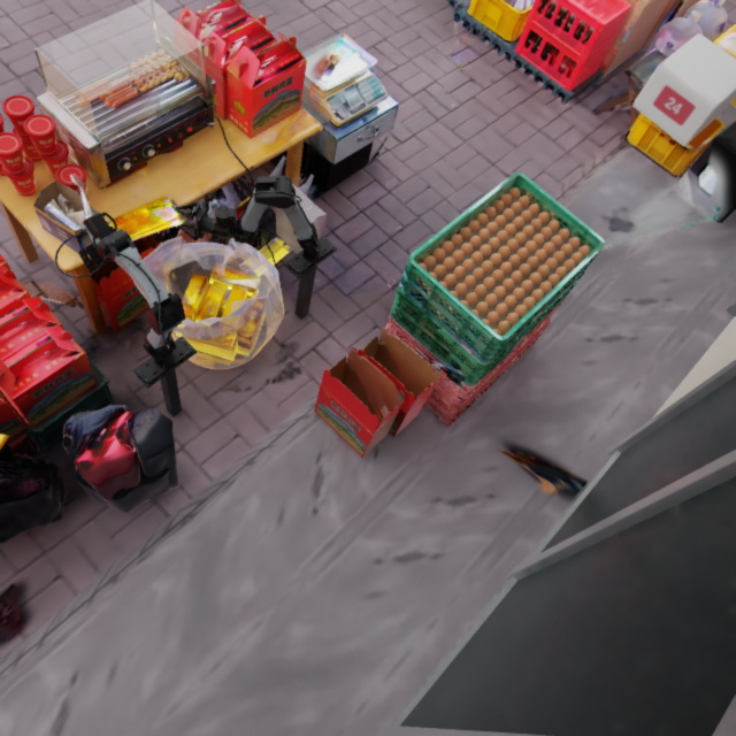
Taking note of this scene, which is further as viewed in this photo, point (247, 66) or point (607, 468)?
point (607, 468)

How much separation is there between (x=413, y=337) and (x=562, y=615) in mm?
1183

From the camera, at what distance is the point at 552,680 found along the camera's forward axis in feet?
4.493

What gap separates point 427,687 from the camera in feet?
7.541

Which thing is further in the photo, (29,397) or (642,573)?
(29,397)

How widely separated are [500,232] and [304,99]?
118.1 cm

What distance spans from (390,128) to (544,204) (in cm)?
104.4

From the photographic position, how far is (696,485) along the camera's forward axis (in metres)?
1.523

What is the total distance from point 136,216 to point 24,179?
37.9 centimetres

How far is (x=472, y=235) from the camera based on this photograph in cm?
246.6

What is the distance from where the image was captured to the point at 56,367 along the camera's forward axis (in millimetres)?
2298

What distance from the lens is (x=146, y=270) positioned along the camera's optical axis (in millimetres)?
1942

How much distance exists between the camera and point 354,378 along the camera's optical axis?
263.1 centimetres

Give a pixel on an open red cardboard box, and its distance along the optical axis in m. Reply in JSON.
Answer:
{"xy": [409, 363], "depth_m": 2.586}

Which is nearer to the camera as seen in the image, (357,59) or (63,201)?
(63,201)

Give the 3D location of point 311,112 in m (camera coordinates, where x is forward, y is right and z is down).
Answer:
(3.031, -0.253, -1.136)

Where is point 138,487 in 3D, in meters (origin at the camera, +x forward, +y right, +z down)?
(2.347, -0.789, 0.409)

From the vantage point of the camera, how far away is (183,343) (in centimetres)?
238.6
